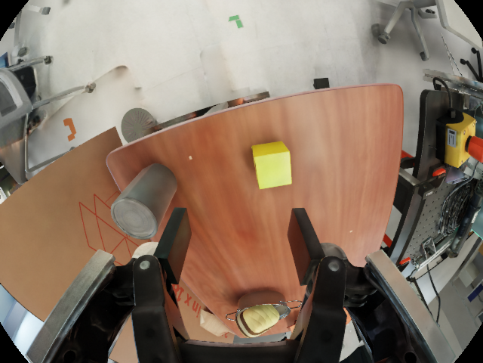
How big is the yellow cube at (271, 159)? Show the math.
Actual size ≈ 3.9 cm
Endpoints: (269, 143), (276, 186)
Apparent size = √((276 − 269)² + (186 − 143)²) = 44 px
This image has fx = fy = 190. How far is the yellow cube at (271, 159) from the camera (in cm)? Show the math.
Depth = focal length × actual size / apparent size = 190 × 3.9 / 44 = 16.8 cm
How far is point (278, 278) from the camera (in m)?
0.278
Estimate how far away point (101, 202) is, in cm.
18.9
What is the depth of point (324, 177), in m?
0.192
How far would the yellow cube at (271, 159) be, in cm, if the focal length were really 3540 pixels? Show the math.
Depth = focal length × actual size / apparent size = 3540 × 3.9 / 44 = 313.8 cm
